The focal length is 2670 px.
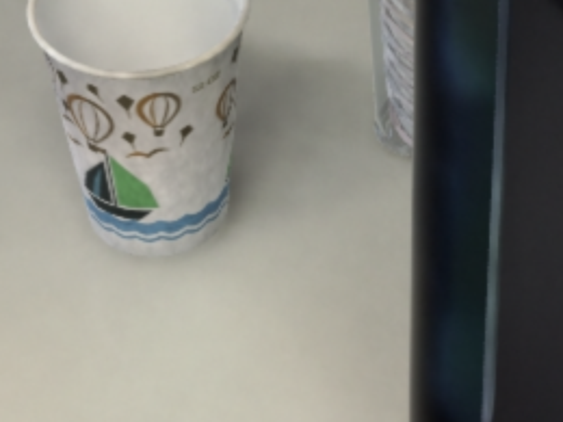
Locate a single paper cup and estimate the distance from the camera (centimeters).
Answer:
(113, 81), 103.9 centimeters

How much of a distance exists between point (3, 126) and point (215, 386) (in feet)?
0.615

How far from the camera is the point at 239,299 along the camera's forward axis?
3.612ft

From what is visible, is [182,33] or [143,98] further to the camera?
[182,33]

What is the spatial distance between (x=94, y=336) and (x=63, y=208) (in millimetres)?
78

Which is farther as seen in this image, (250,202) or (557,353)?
(250,202)

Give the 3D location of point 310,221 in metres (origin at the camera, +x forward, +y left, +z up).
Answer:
(1.133, -0.012, -0.005)

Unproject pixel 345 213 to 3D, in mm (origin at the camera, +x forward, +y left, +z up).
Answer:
(1136, -27, -1)

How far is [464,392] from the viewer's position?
898 millimetres

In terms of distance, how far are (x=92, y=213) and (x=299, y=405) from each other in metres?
0.132

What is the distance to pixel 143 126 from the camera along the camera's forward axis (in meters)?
1.058

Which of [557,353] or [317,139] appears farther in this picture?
[317,139]

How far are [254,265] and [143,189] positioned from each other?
0.062 m

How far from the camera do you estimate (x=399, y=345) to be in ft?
3.539

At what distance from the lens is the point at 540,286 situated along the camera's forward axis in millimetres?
883

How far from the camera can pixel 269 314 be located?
1.094m

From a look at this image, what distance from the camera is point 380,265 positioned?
111.2cm

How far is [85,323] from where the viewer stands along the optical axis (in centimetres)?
109.4
